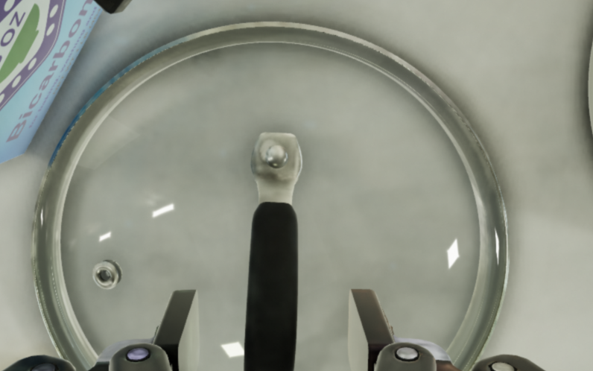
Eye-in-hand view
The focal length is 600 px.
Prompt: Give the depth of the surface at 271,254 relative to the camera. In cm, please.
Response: 15.9 centimetres

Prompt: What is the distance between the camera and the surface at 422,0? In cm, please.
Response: 20.8 centimetres

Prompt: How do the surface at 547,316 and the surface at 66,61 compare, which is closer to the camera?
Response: The surface at 66,61

